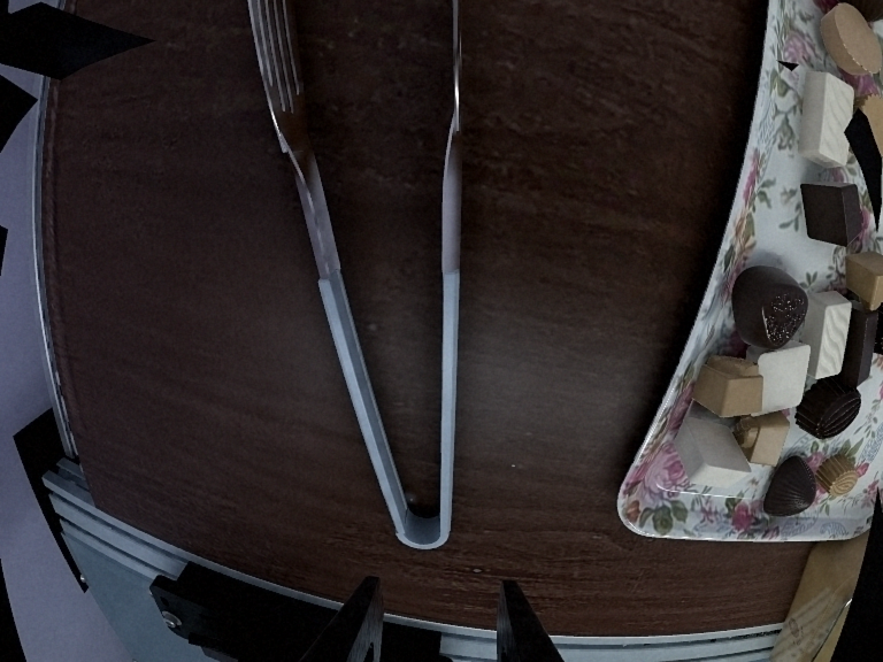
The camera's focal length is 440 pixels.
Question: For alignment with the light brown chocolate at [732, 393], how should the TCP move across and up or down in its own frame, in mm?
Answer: right by 101 mm, up by 20 mm

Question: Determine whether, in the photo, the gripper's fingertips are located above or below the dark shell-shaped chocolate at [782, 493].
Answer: below

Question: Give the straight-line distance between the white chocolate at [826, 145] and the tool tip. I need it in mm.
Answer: 187 mm

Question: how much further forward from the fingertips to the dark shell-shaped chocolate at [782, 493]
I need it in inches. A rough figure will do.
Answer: 3 in

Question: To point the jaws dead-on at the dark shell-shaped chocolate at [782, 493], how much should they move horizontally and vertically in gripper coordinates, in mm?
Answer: right by 162 mm, down by 42 mm

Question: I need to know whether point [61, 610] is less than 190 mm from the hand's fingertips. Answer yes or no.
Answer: no

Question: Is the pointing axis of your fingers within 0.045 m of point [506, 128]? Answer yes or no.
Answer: no

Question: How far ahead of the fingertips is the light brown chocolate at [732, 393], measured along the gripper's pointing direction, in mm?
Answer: 59 mm

